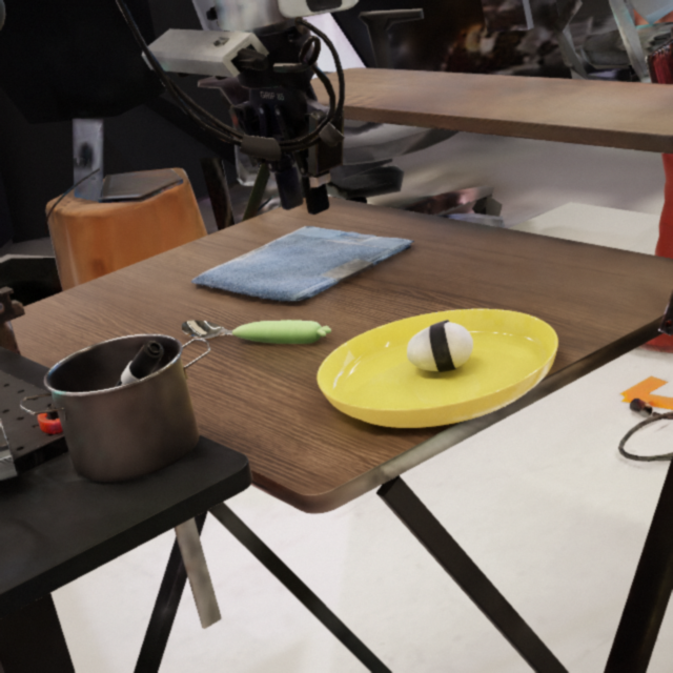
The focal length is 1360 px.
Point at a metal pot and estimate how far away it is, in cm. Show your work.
Pixel: (155, 404)
Edge pixels: (27, 396), (194, 414)
Apparent span = √((194 − 27)² + (414 − 396)²) = 168 px
Real span ≈ 11.3 cm
Distance from the camera = focal length × real span / apparent span = 1360 × 11.3 / 168 = 91.5 cm
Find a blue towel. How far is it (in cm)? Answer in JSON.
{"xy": [281, 260], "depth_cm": 137.7}
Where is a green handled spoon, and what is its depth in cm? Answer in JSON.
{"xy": [292, 332], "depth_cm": 116.5}
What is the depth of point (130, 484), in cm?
90.6
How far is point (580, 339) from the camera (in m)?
1.061
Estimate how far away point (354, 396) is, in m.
1.034
